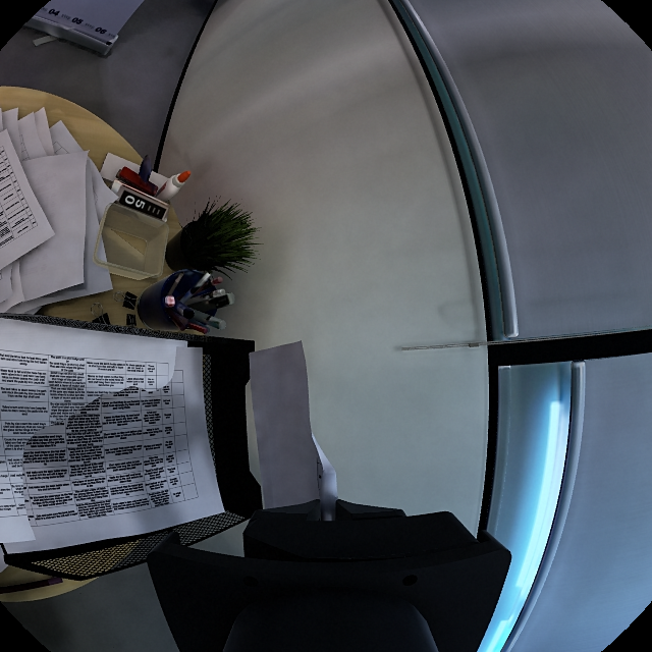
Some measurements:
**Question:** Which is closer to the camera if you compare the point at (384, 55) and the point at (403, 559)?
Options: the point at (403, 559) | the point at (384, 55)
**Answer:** the point at (403, 559)

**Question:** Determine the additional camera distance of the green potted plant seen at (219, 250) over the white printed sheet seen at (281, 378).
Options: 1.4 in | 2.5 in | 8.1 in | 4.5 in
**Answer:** 8.1 in

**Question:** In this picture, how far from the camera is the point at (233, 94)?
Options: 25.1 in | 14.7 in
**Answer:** 25.1 in

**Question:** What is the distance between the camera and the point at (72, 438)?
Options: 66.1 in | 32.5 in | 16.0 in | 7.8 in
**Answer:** 7.8 in

